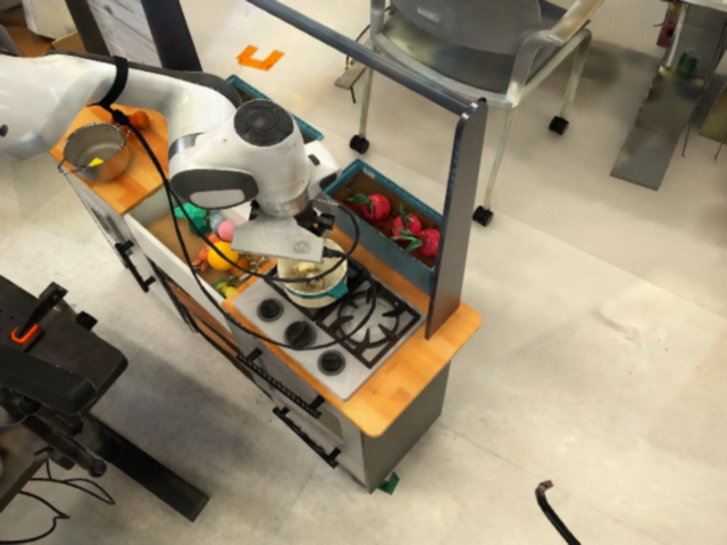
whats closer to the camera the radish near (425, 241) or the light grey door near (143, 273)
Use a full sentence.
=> For the radish near (425, 241) versus the light grey door near (143, 273), closer to the camera is the radish.
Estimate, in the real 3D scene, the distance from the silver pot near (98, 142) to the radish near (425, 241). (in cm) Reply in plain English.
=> Straight-line distance, the silver pot near (98, 142) to the radish near (425, 241): 83 cm.
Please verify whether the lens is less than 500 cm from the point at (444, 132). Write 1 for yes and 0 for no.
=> 1
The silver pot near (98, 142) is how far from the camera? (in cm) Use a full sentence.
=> The camera depth at the silver pot near (98, 142) is 142 cm.
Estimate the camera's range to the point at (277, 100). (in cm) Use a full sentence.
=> The picture puts the point at (277, 100) at a depth of 232 cm.
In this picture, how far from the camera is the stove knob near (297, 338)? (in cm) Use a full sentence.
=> The camera sees the stove knob near (297, 338) at a depth of 112 cm.
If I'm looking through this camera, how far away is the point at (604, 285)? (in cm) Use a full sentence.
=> The distance between the lens and the point at (604, 285) is 185 cm.
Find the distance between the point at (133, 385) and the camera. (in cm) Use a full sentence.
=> The distance from the camera to the point at (133, 385) is 174 cm.
